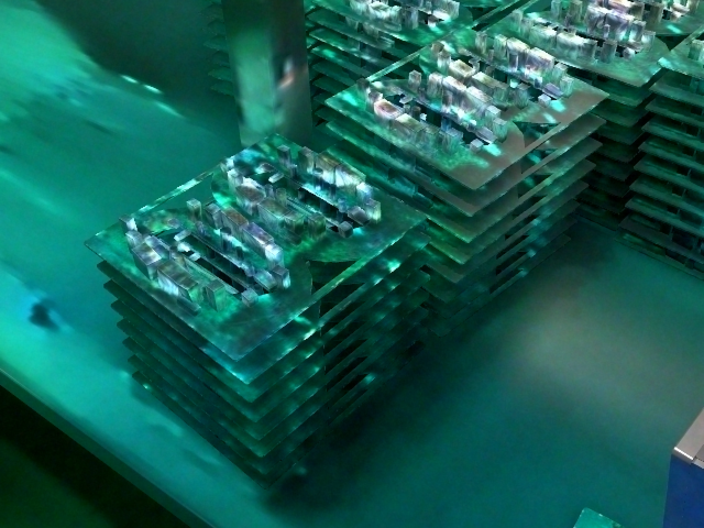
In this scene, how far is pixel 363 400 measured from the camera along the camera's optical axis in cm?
60.9

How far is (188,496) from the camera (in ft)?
1.826

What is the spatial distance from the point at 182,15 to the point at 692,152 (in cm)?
73.3

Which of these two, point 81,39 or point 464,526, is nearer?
point 464,526

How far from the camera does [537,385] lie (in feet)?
2.039

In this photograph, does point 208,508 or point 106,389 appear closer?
point 208,508

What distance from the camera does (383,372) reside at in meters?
0.630

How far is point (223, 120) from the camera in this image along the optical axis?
3.013ft

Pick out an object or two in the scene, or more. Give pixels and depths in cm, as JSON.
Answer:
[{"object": "circuit board", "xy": [207, 306], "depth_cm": 49.9}]

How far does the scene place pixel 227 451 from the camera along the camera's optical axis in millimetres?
578

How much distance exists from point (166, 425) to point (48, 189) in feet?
1.128

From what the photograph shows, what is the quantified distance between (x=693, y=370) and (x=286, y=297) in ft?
1.101

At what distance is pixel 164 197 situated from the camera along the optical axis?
1.899ft

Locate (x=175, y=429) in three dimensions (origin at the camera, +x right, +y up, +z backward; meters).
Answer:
(-0.130, -0.122, -0.599)

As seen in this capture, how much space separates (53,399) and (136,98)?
1.483 ft

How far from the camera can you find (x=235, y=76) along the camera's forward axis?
758 millimetres

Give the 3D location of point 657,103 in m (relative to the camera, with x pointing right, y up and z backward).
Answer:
(0.251, 0.131, -0.666)

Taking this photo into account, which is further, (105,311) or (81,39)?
(81,39)
